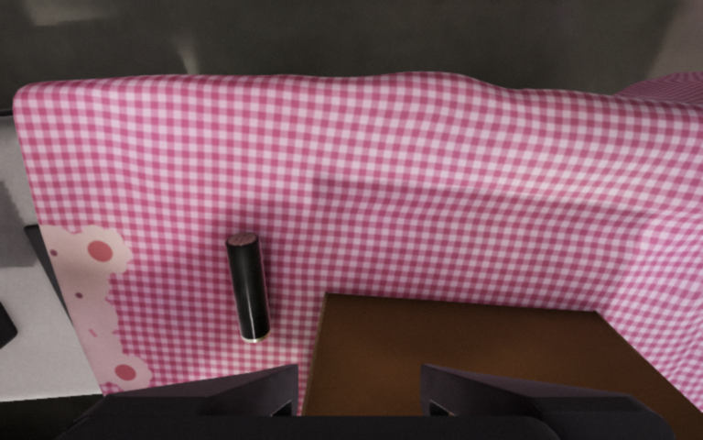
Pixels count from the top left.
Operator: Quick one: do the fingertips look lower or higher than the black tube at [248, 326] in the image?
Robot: lower
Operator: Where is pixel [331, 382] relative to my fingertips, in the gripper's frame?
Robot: left: 1.3 centimeters, down: 2.9 centimeters, forward: 5.6 centimeters
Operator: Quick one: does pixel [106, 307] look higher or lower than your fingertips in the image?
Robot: higher
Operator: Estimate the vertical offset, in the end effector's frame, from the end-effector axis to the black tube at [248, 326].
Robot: down: 2.1 centimeters
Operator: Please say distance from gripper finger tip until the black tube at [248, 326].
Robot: 13.6 centimeters
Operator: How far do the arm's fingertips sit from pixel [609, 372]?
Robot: 16.7 centimeters
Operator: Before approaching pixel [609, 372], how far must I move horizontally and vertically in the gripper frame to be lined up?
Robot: right: 14.4 centimeters, down: 3.5 centimeters
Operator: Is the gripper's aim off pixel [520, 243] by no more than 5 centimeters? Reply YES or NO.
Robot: NO
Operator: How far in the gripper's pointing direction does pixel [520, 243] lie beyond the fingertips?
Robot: 11.7 centimeters
